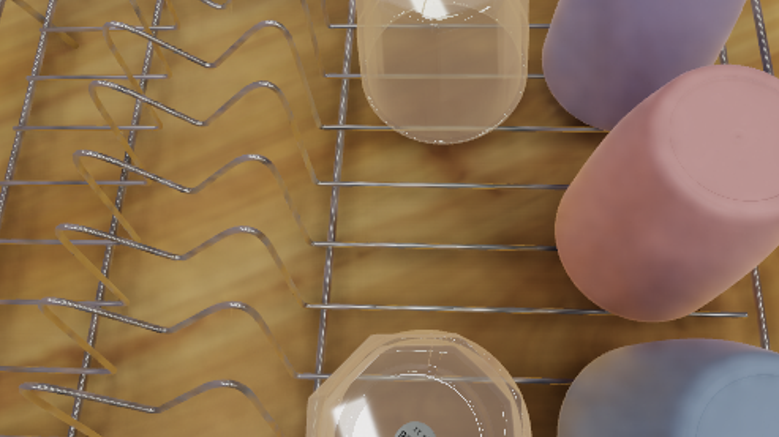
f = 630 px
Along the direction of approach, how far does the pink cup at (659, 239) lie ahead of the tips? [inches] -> 3.6 inches
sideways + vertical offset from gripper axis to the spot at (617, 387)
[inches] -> 3.1 inches right / 2.4 inches down
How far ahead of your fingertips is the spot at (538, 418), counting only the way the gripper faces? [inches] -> 4.8 inches
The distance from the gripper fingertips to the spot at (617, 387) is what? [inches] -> 4.7 inches
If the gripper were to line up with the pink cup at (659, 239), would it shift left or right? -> right
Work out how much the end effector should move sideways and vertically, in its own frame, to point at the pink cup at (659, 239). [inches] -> 3.6 inches right / 0.8 inches down
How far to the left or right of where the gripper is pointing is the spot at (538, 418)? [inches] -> 2.7 inches right
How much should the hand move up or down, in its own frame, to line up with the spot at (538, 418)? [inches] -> 5.6 inches down
